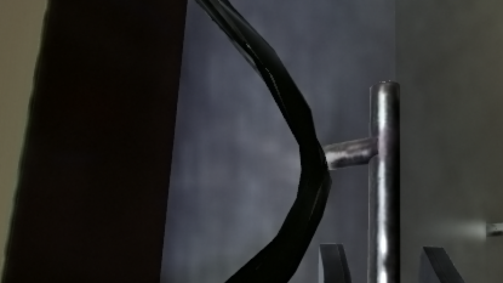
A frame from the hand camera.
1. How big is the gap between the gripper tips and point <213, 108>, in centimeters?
Approx. 7.3 centimeters.
